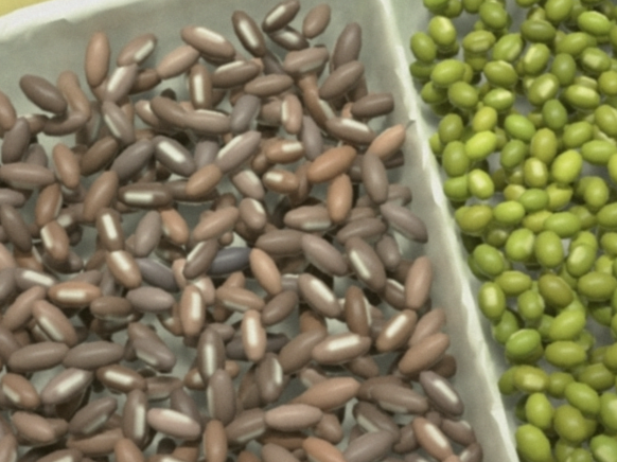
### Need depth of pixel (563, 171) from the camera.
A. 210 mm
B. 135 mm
A

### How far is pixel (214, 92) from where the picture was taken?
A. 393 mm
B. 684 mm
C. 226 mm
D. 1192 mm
C

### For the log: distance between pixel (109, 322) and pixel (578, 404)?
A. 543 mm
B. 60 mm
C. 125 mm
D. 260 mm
B

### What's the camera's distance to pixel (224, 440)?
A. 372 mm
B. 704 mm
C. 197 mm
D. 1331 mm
C

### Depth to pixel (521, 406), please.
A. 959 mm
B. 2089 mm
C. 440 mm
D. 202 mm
D

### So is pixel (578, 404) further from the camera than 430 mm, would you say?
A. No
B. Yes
A

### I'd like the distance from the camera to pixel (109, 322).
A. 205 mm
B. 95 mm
A

